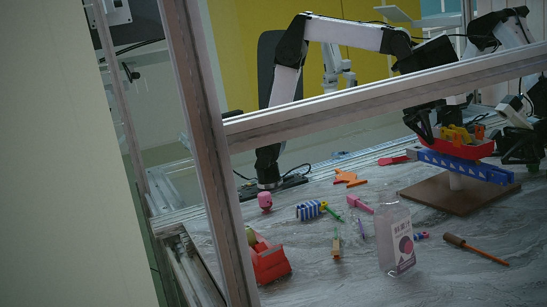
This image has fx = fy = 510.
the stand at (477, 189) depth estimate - 1.13 m
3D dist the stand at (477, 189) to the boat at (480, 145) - 0.14 m
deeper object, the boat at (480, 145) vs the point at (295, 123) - The boat at (480, 145)
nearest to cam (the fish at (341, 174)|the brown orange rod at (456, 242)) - The brown orange rod
